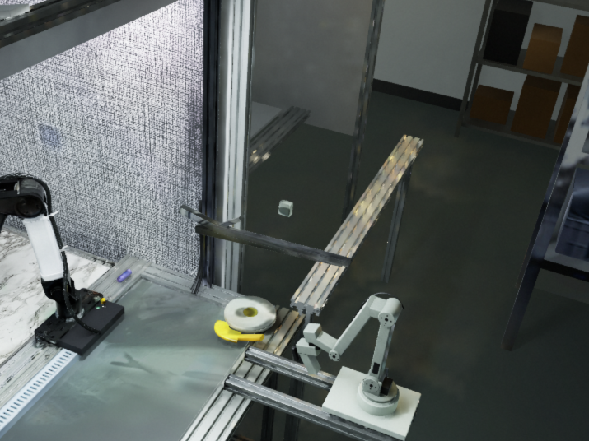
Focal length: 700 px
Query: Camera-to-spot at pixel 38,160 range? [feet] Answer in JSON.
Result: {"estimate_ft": 6.8}
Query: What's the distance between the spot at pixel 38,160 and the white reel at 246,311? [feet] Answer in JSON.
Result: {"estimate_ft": 2.5}
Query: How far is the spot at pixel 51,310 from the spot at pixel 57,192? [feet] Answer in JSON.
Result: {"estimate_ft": 1.3}
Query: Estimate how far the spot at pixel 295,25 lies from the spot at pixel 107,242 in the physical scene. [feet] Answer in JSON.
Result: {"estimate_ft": 4.3}
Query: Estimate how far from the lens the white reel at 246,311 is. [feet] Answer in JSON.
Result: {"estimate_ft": 6.2}
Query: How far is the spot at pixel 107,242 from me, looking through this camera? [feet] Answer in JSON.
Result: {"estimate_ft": 7.0}
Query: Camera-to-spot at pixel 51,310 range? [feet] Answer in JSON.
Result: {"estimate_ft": 6.2}
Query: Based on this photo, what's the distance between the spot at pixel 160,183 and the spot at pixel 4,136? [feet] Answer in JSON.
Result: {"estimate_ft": 1.7}
